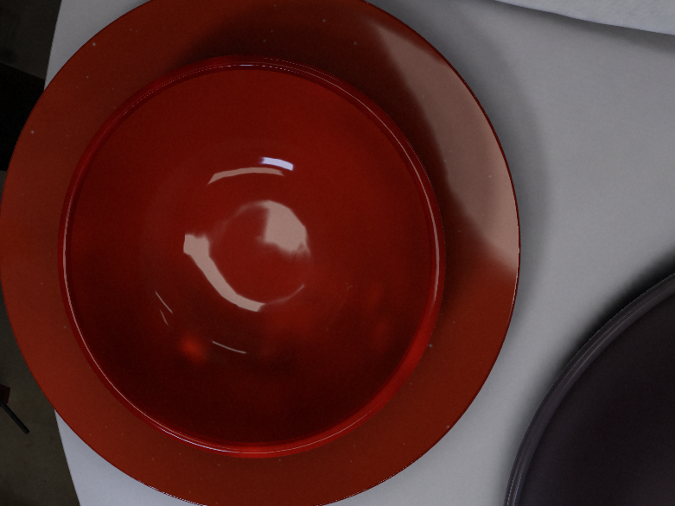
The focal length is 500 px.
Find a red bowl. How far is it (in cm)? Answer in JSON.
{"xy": [271, 226], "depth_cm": 25.0}
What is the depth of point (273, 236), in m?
0.250
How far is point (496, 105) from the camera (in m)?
0.234
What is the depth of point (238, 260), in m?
0.255
